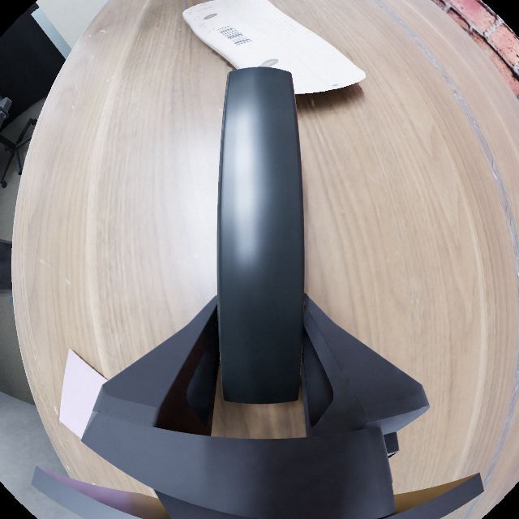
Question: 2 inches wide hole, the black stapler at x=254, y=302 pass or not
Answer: yes

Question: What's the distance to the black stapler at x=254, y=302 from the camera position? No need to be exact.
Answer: Looks like 3 inches.

